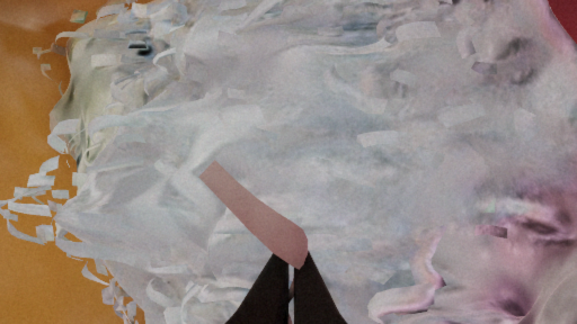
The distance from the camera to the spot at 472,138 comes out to 14.9 centimetres.
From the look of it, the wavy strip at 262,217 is 8.6 centimetres from the camera.
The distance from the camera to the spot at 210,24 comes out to 17.0 centimetres.
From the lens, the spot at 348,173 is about 13.4 centimetres away.
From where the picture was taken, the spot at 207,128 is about 14.1 centimetres away.
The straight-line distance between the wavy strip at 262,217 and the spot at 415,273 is 7.3 centimetres.
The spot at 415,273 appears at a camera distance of 13.7 centimetres.
